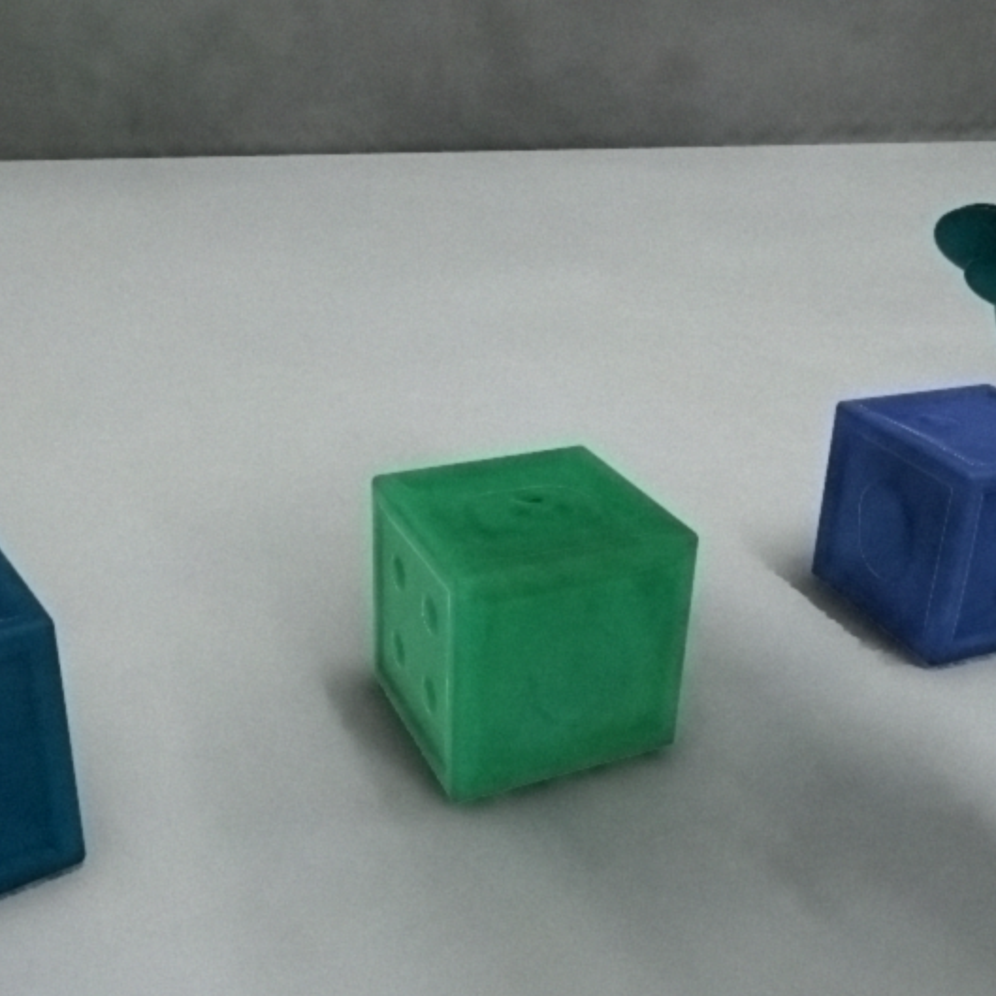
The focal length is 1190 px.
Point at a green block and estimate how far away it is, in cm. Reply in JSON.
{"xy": [578, 642], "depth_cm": 24.1}
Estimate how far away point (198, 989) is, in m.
0.200
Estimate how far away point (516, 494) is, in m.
0.259
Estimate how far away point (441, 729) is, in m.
0.246
